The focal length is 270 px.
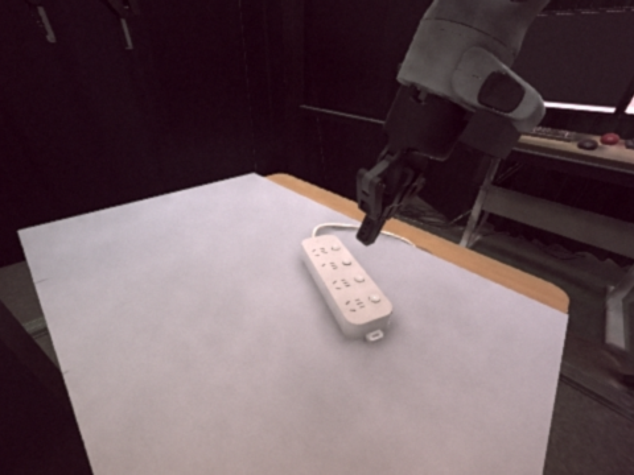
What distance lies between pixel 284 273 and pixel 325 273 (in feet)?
0.269

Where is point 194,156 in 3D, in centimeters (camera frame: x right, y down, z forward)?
(-75.0, -51.0, 173.6)

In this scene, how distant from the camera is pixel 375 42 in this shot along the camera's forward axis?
1455 millimetres

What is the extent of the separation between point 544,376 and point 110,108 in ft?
6.419

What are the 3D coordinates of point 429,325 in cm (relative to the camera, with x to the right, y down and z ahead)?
(15.8, 12.1, 35.5)

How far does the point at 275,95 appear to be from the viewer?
6.162 feet

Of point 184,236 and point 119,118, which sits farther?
point 119,118

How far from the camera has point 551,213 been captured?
4.272 ft

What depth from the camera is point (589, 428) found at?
848 millimetres

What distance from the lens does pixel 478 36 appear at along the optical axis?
192mm

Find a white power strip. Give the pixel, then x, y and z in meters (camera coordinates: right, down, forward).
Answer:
(348, 292), at (0.046, 0.075, 0.364)

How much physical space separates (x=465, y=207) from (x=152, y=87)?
214.8cm

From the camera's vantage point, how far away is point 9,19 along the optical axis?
1.204 m

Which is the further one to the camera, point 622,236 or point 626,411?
point 622,236

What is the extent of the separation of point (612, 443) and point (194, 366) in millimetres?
1332

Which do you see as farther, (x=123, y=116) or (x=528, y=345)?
(x=123, y=116)

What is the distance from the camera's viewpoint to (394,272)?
451 mm

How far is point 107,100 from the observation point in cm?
144.8
